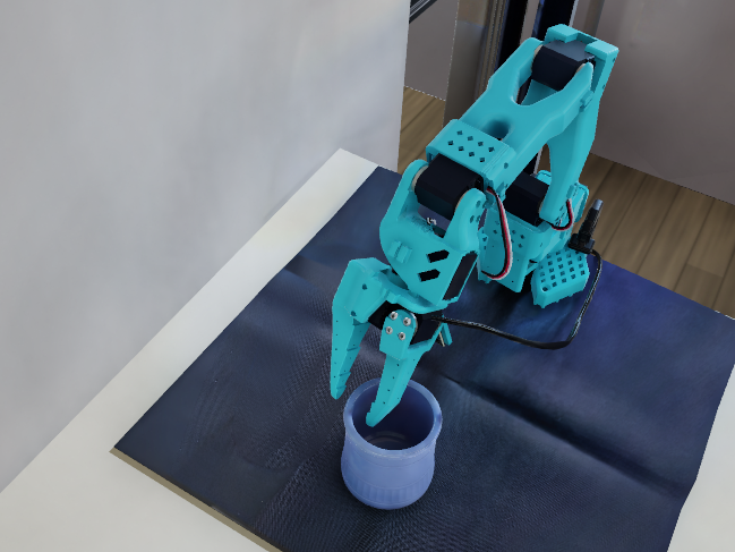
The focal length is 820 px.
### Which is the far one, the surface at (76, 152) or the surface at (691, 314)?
The surface at (691, 314)

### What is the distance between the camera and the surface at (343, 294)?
Around 551 mm

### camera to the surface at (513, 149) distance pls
Around 528 mm

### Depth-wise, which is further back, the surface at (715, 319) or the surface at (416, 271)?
The surface at (715, 319)

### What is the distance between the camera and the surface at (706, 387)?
Around 688 mm

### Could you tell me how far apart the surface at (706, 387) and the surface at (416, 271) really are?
Around 320 mm

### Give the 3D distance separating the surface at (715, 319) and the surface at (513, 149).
Around 334 mm

